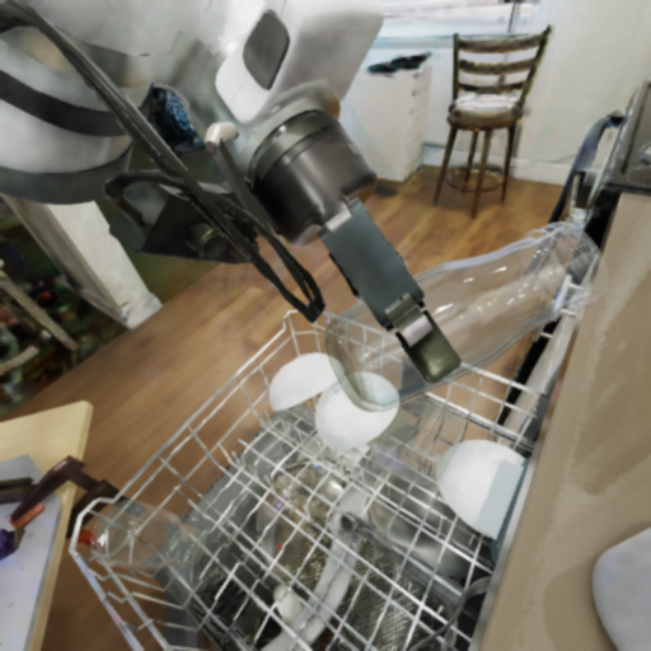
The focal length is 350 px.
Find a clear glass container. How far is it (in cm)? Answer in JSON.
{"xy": [154, 534], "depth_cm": 46.1}
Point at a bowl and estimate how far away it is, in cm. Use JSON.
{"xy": [304, 378], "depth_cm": 64.1}
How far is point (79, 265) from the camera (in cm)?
168.4
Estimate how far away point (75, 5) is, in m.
0.142
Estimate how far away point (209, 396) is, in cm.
149.9
